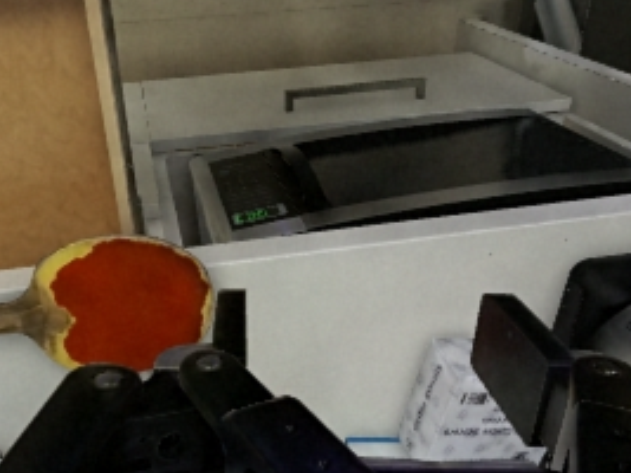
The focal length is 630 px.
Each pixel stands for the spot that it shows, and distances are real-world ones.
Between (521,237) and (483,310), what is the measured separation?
0.513m

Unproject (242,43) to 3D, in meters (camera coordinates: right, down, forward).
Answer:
(-0.161, -0.391, 1.341)

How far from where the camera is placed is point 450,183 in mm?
812

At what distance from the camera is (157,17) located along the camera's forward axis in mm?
1270

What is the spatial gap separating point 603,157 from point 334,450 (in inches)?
33.87

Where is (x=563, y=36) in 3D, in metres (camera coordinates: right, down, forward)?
(0.464, -0.373, 1.321)

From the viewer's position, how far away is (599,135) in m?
1.027

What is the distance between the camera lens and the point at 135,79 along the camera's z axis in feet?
4.291

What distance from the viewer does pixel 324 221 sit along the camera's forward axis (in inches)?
27.77

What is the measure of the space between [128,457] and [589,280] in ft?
2.169

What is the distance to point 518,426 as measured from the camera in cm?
14.4

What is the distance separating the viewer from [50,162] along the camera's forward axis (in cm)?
64.8

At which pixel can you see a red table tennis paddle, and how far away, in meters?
(76, 299), 0.532 meters

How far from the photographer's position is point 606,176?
0.793 metres
